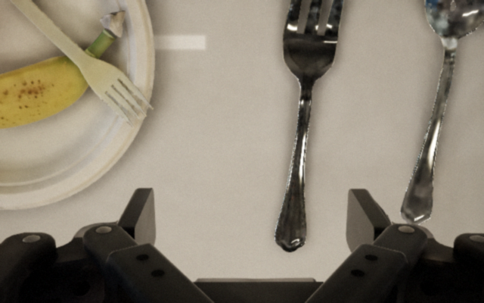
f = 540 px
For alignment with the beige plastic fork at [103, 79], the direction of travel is left.
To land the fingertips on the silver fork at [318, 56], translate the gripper 2.1 inches right, 1.4 inches up and 8.2 inches forward.
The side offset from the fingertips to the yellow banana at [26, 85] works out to 6.1 inches left.
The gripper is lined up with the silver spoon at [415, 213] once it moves 5.2 inches right and 3.3 inches down.
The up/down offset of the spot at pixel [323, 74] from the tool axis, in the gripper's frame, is 0.9 inches up.
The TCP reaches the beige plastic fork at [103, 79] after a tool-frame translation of 4.1 inches left, 0.8 inches up and 7.6 inches forward.
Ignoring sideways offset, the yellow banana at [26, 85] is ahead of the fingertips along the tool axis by 7.2 inches.
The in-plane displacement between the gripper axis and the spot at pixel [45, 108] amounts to 5.7 inches left and 0.1 inches up.
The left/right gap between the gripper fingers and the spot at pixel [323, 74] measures 2.2 inches right.
